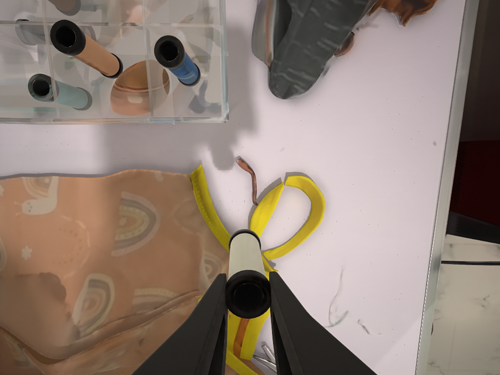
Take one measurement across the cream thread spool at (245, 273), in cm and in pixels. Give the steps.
Real span ≈ 1.6 cm
Endpoints: (228, 273), (265, 273)
Apparent span = 265 - 228 = 37 px
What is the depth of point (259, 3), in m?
0.198
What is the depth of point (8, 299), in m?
0.220
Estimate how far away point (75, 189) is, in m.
0.216
